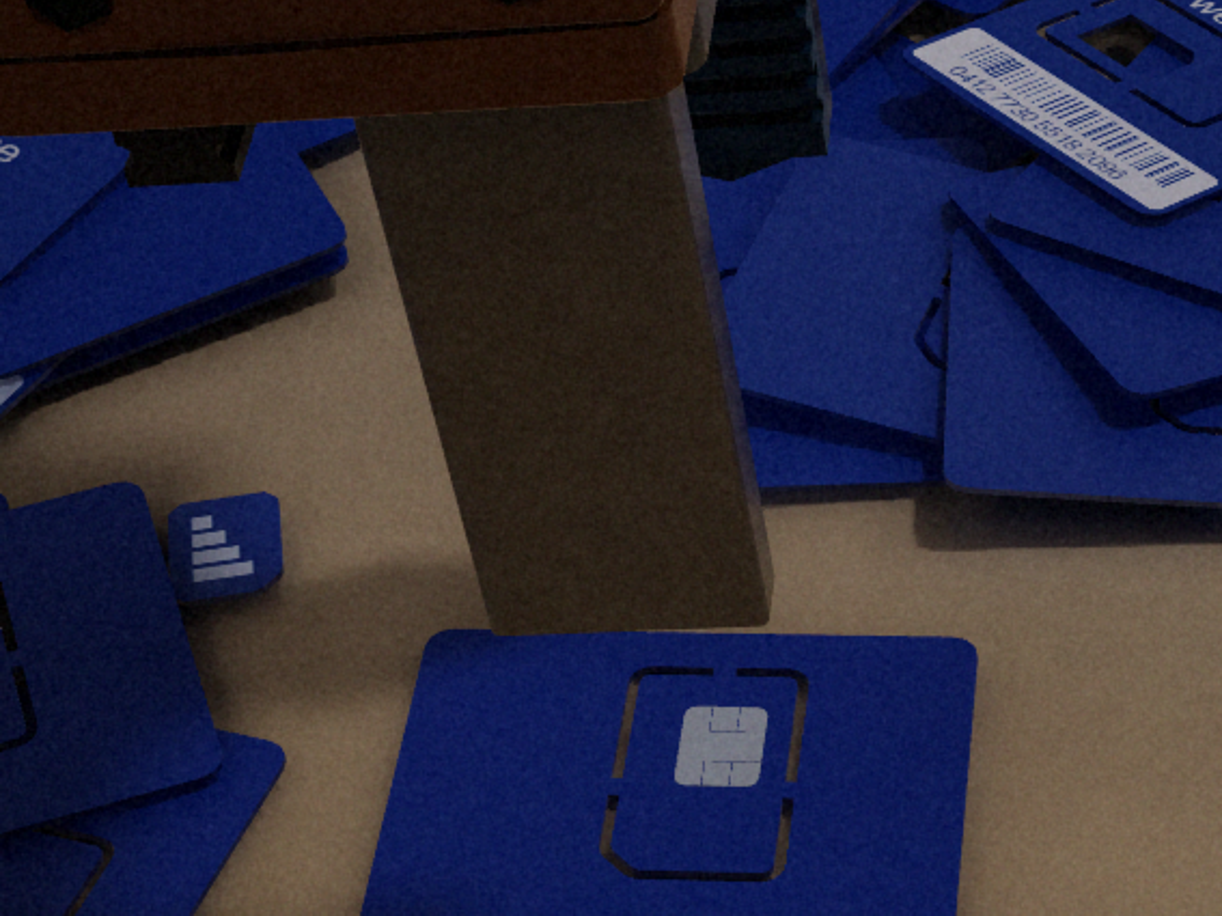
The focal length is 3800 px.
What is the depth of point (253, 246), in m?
0.42
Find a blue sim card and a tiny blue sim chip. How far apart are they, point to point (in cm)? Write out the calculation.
Blue sim card: at (119, 740), depth ≈ 37.1 cm
Tiny blue sim chip: at (223, 548), depth ≈ 39.3 cm
Gap in the image plane ≈ 1.9 cm
Depth gap = 39.3 - 37.1 = 2.2 cm
Total distance = sqrt(gap in the image plane^2 + depth gap^2) = sqrt(1.9^2 + 2.2^2) = 2.9 cm
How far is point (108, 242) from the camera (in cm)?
42.3
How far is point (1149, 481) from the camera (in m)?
0.39
